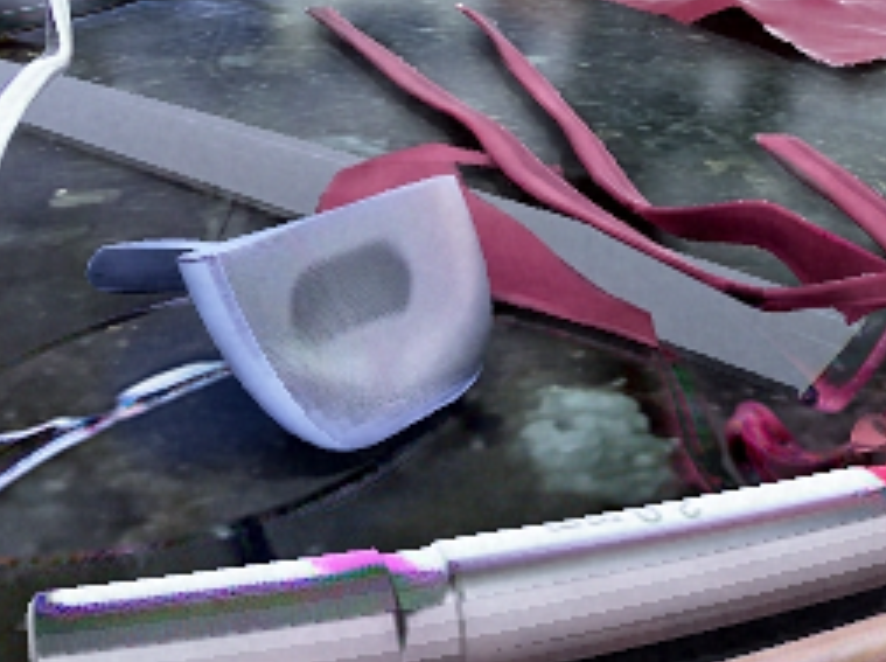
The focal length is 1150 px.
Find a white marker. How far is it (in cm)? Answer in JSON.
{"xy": [502, 586], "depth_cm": 13.4}
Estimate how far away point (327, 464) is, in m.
0.18
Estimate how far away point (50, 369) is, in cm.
20.9
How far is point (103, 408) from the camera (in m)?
0.20
